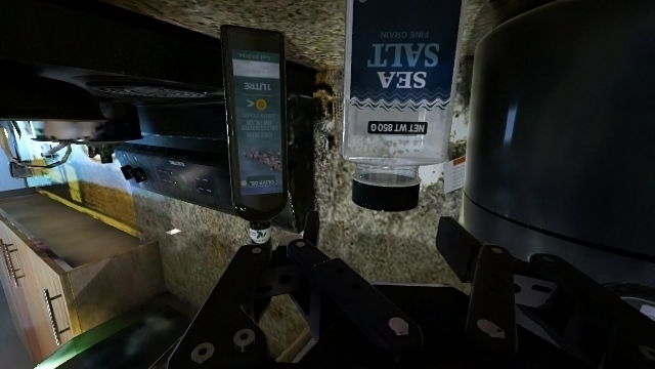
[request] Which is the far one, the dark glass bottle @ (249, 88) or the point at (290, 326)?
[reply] the point at (290, 326)
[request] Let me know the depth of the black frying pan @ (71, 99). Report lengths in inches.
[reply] 10.7 in
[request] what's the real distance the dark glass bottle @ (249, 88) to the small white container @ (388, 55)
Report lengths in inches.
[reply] 7.6 in
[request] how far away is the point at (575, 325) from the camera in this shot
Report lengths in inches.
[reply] 3.7 in
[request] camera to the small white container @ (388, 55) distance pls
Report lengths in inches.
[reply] 6.3 in
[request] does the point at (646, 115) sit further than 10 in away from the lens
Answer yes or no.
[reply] no
